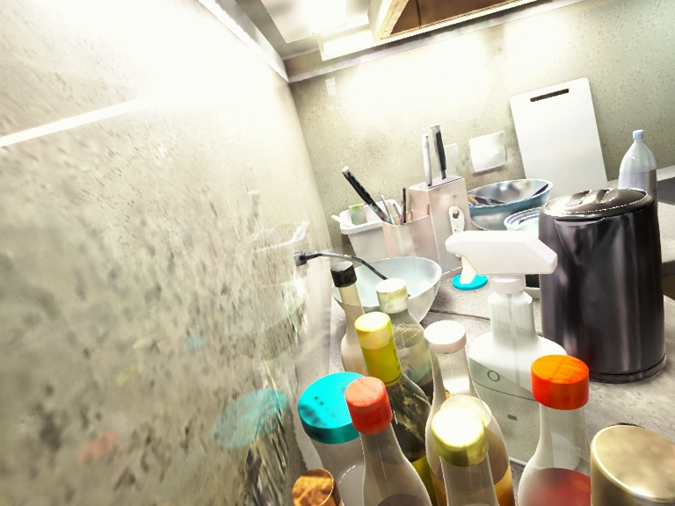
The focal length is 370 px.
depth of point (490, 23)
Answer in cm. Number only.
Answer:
114.1
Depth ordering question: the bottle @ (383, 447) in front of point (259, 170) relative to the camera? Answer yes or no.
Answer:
Yes.
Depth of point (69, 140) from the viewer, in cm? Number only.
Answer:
16.7
